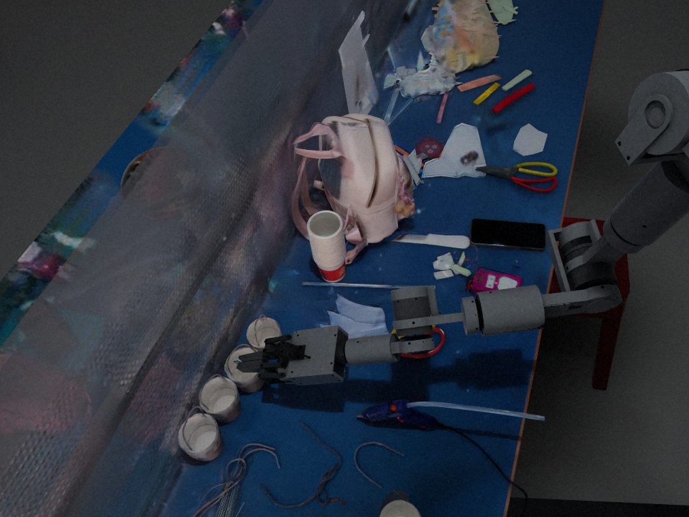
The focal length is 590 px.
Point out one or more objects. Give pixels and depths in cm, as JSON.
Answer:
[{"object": "black phone", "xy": [519, 235], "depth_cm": 133.3}, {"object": "cut white paper", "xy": [467, 150], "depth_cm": 152.2}, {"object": "pale pink backpack", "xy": [364, 171], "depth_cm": 121.4}]

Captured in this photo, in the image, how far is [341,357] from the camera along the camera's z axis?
1.00 metres

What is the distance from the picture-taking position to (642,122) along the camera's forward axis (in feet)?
2.08

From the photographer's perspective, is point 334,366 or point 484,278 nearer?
point 334,366

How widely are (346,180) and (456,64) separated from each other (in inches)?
26.51

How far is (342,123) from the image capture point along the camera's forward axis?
48.66 inches

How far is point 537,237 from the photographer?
132.5 cm

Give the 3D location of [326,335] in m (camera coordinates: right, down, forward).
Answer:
(-0.031, 0.135, 1.033)

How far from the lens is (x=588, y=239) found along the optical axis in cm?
95.2

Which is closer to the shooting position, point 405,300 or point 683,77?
point 683,77

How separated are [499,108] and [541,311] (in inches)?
33.32

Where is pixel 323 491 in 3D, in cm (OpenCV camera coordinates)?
(-3.7, 41.4, 104.8)

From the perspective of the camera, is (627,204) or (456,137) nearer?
(627,204)

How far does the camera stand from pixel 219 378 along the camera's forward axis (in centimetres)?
113.0

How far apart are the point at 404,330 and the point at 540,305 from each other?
21.4cm

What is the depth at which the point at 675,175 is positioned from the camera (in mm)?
747

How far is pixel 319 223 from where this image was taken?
1.24 meters

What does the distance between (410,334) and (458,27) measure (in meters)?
1.22
